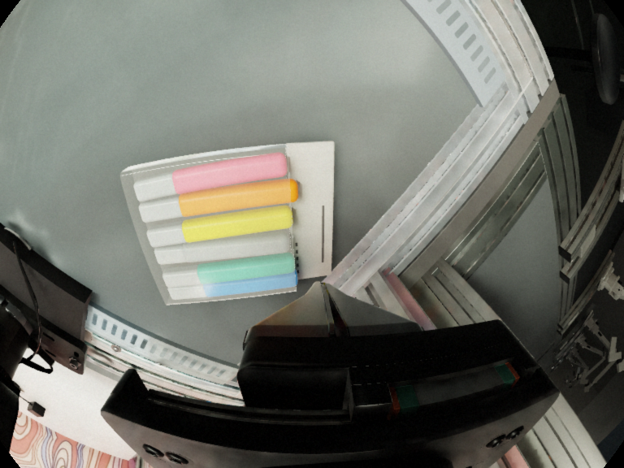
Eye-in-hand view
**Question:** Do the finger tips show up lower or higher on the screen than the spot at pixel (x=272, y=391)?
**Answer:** higher

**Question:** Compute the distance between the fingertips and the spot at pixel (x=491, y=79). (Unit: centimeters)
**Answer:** 20.4 cm

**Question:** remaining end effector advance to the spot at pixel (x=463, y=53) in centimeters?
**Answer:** 4.8 cm

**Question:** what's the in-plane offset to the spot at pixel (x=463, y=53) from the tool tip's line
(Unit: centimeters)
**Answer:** right 10.2 cm / up 15.4 cm

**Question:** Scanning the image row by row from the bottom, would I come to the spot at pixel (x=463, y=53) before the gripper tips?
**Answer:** no

